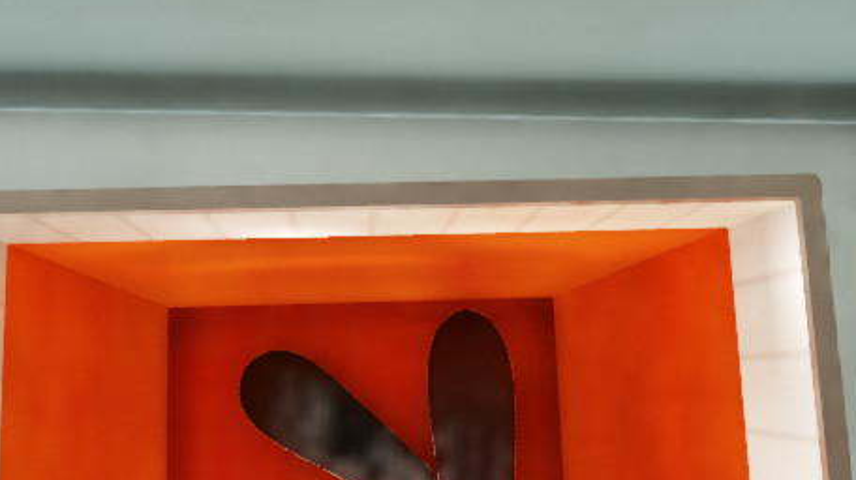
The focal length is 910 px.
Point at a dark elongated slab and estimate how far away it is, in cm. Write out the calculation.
Location: (374, 462)
Edges: (314, 464), (360, 403)
Size in the image = √((360 - 314)² + (464 - 403)²) = 76 px
Real size ≈ 1.3 cm
Depth = focal length · real size / size in the image = 910 · 1.3 / 76 = 15.6 cm
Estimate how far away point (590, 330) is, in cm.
13.7
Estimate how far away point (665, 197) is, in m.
0.073
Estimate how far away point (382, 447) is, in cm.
15.3
